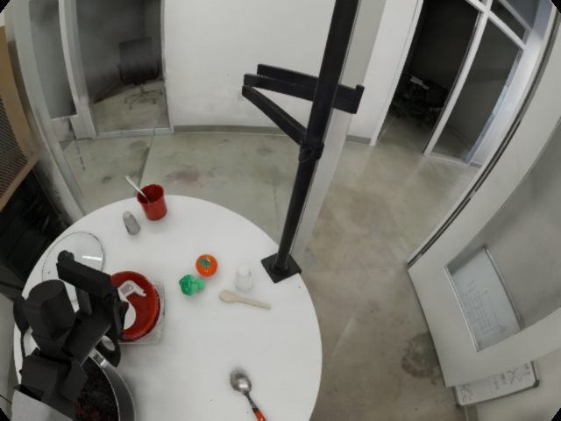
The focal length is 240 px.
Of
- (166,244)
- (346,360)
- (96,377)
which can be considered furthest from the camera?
(346,360)

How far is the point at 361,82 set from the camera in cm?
56.7

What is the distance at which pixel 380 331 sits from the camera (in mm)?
1209

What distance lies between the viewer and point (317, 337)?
0.504 meters

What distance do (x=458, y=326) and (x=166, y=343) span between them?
4.775 ft

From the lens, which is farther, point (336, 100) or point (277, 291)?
point (277, 291)

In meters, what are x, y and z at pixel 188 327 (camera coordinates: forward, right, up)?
(0.475, -0.215, -0.272)

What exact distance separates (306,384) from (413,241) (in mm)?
1691

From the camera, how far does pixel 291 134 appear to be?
0.377 meters

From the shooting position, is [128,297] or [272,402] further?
[128,297]

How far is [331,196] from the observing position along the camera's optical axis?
1.965 m

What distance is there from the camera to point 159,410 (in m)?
0.325

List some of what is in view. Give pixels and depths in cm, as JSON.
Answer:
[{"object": "green broccoli", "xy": [188, 288], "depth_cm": 49.9}, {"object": "wooden spoon", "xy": [227, 296], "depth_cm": 54.4}, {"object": "red mug", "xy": [153, 192], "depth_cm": 67.9}, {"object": "white tapered container", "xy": [241, 277], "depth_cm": 52.2}, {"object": "black pot", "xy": [94, 364], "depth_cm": 34.3}]

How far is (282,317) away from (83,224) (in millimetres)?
702

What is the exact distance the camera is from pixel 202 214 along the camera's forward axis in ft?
2.336

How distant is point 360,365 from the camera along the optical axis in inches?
41.85

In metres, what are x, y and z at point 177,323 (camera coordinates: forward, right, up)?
(0.476, -0.242, -0.265)

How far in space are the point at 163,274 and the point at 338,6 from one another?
0.659 metres
